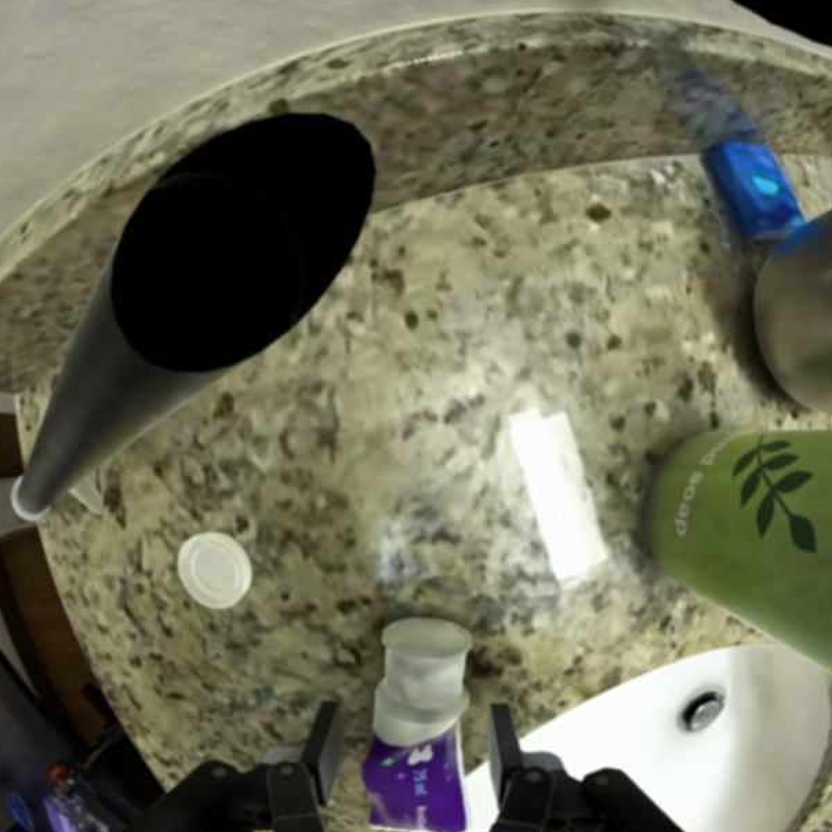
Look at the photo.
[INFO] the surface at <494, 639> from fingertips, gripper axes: Right 0.031 meters, up 0.026 meters and forward 0.019 meters
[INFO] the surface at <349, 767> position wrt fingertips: Left 0.032 meters, down 0.049 meters and forward 0.020 meters
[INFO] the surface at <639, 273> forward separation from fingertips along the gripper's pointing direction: 0.019 meters
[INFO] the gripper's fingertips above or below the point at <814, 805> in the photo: Above
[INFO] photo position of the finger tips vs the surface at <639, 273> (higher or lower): Lower
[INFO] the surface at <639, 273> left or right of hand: Right
